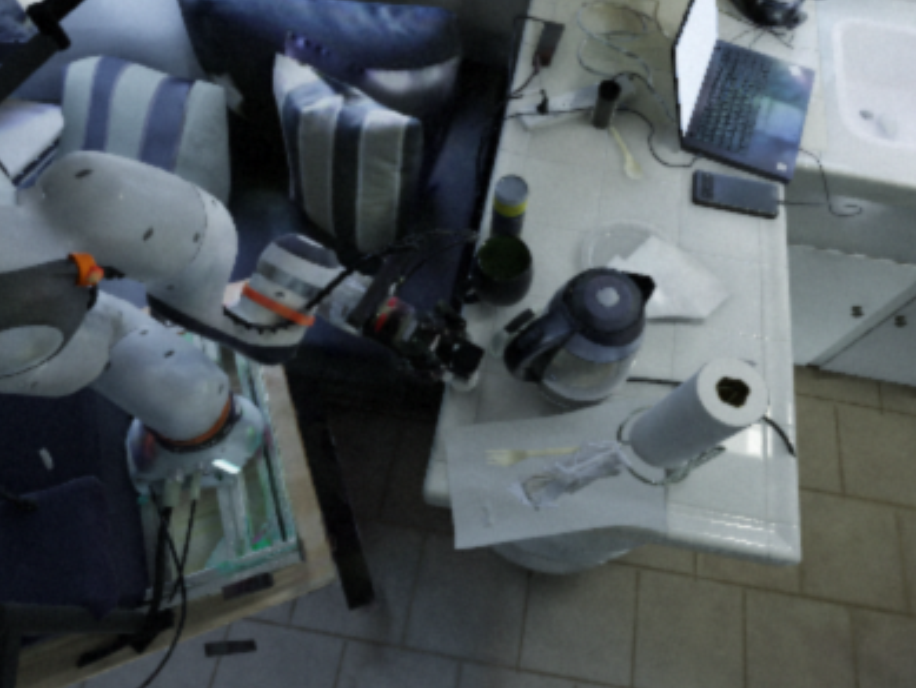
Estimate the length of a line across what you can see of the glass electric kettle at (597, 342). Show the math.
True size ≈ 15.3 cm
Endpoints: (550, 299), (630, 371)
Size in pixels = sqrt((630 - 550)^2 + (371 - 299)^2) = 108 px
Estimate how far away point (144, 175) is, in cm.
54.8
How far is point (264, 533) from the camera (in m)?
1.043
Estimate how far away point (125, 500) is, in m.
1.012
